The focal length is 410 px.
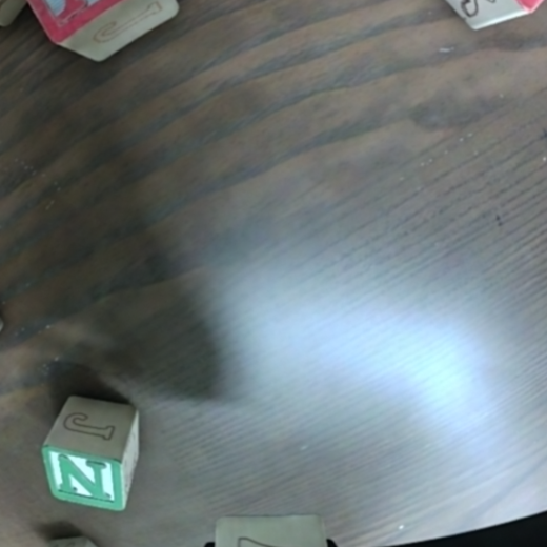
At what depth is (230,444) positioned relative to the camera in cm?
15.5

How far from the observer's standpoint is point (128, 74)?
106 mm

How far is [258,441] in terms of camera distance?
0.155 meters

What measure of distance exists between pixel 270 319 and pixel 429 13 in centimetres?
11.6

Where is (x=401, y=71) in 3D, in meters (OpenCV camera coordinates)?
(0.040, -0.063, 0.112)

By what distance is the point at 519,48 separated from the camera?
11.0 centimetres

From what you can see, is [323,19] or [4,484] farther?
[4,484]

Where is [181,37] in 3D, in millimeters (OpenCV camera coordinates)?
(-26, -70, 104)

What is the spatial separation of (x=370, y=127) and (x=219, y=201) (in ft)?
0.170

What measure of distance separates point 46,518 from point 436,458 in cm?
20.6

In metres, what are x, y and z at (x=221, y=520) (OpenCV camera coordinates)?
(-0.014, 0.067, 0.096)

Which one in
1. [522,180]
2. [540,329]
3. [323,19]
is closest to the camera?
[323,19]

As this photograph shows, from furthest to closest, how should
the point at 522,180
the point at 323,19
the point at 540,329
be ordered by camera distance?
the point at 540,329 > the point at 522,180 > the point at 323,19

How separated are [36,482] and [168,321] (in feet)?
0.394

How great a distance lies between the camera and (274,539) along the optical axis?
91 mm

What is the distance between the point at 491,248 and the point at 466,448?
9.9 centimetres

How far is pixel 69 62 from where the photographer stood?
10.3cm

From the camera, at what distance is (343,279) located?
0.439 feet

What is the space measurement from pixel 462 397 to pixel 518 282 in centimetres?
5.4

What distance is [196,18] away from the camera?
0.336ft

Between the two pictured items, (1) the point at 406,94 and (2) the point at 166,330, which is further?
(2) the point at 166,330

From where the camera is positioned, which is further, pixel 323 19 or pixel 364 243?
pixel 364 243

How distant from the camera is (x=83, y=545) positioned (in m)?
0.168
